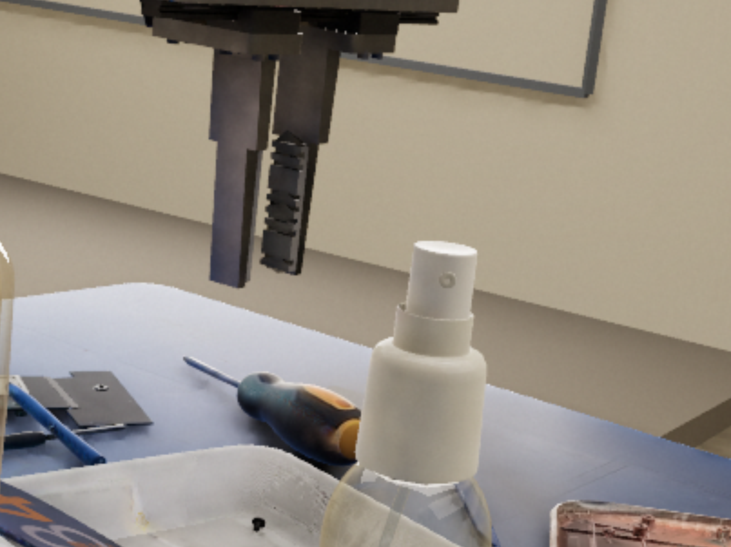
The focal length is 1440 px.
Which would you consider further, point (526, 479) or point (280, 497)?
point (526, 479)

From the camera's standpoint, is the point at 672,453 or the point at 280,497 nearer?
the point at 280,497

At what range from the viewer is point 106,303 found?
31.53 inches

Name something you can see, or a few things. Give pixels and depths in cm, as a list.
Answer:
- blue pry stick [80,448]: 54.9 cm

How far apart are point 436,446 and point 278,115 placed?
0.624 feet

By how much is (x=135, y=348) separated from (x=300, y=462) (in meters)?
0.22

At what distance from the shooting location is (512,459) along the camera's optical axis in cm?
61.5

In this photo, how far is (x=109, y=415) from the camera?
0.60 meters

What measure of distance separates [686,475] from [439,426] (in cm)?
33.1

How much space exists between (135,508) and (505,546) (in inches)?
5.20

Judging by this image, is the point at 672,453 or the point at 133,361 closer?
the point at 672,453

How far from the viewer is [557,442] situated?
0.64m

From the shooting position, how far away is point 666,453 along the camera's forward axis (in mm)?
645

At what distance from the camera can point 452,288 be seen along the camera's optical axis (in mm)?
315

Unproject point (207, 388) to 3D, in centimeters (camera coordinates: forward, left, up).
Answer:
(66.7, 7.2, -5.3)

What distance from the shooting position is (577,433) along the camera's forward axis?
660mm

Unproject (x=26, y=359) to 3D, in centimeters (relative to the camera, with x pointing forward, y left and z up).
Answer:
(68.1, 15.7, -4.0)

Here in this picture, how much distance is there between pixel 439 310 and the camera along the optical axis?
12.44 inches
